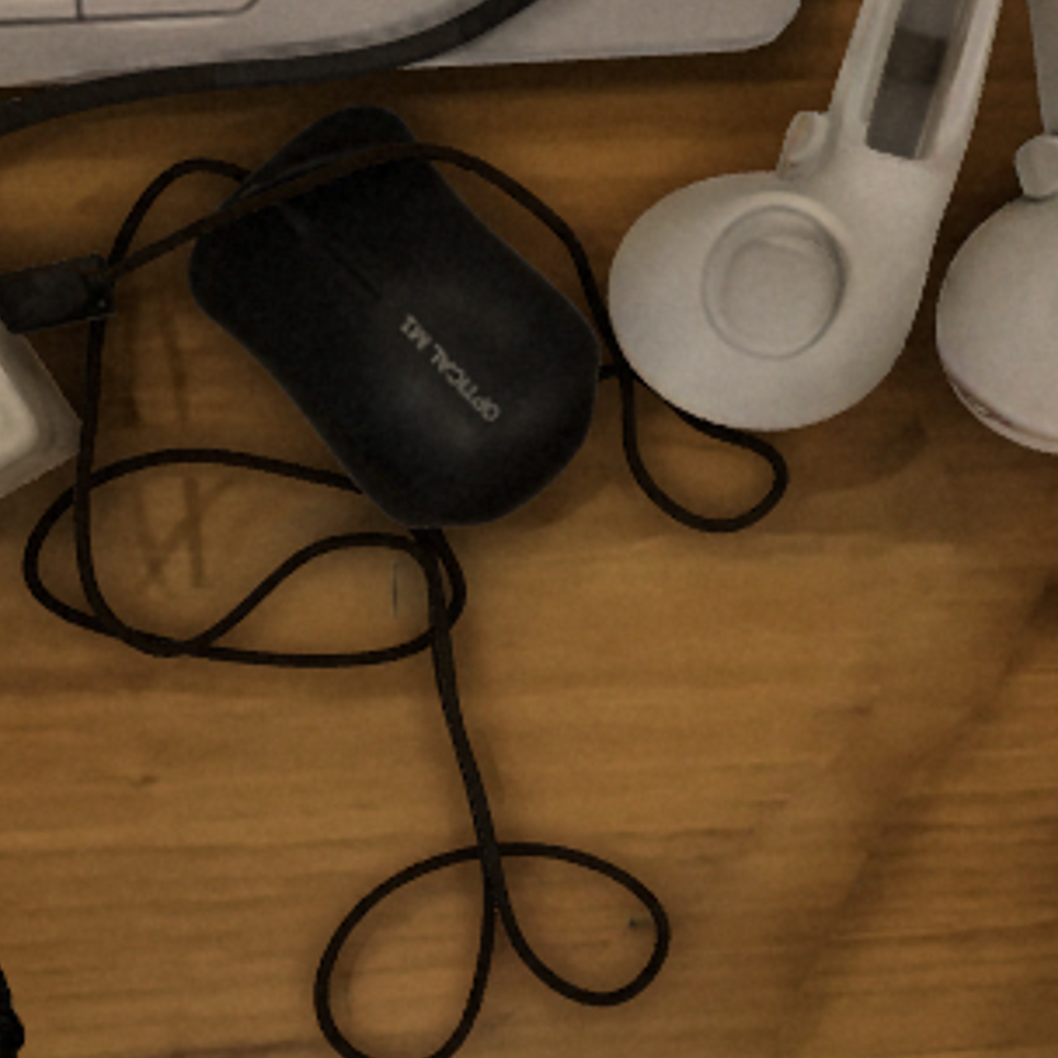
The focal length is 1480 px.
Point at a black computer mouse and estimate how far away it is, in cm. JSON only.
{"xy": [311, 290], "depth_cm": 33.1}
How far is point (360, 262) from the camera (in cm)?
32.9
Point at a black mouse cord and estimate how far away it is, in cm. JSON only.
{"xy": [426, 558], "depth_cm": 35.2}
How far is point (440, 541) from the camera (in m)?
0.36
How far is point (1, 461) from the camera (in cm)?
32.4
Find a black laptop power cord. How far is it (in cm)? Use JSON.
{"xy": [495, 5], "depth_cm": 33.6}
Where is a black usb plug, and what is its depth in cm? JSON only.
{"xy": [33, 301], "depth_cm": 33.8}
